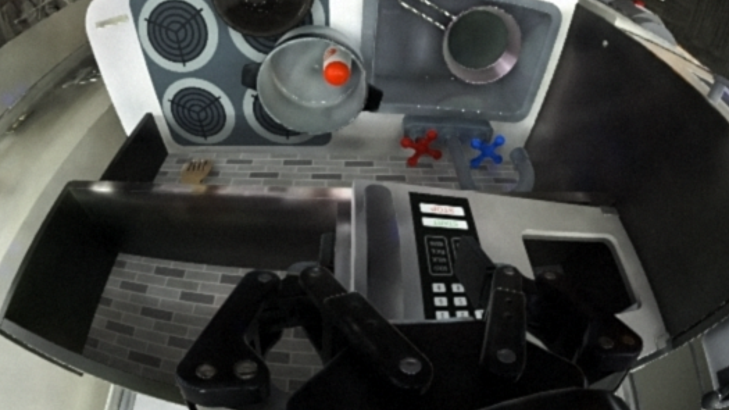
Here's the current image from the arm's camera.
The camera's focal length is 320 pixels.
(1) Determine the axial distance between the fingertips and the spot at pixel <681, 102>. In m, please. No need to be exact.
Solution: 0.02 meters ahead.
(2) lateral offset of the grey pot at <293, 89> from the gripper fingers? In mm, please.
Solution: It comes to 94 millimeters to the left.
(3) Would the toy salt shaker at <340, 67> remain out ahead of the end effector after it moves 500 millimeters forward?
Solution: No.
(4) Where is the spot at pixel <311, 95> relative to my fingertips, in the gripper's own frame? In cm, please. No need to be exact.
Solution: In the end effector's own frame, reaching the spot at pixel <311, 95> takes a move of 7 centimeters to the left, 8 centimeters up and 28 centimeters forward.
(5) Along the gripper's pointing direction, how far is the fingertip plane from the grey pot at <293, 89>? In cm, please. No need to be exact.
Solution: I'd say 27 centimeters.
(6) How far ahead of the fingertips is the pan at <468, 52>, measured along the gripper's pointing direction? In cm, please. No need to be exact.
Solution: About 31 centimeters, forward only.
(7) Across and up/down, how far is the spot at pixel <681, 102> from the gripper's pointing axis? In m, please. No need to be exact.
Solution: It's 0.26 meters to the right and 0.10 meters up in the gripper's frame.
